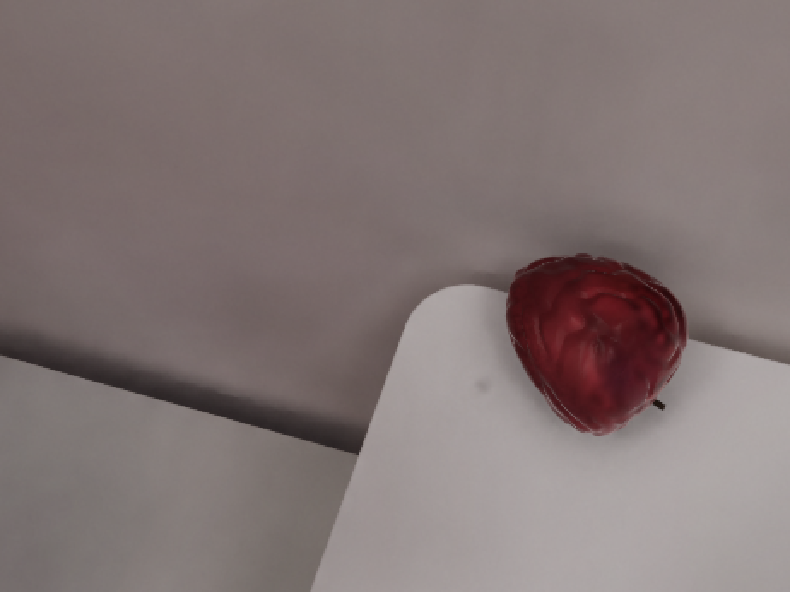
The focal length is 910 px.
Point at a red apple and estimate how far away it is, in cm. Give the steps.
Pixel: (577, 339)
Edges: (565, 254), (637, 415)
Span in the image = √((637 - 565)² + (415 - 254)²) = 176 px
Actual span ≈ 6.8 cm
Distance from the camera = focal length · actual span / span in the image = 910 · 6.8 / 176 = 35.2 cm
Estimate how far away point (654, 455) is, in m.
0.373
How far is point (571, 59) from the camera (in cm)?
30.5
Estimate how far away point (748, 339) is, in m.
0.424
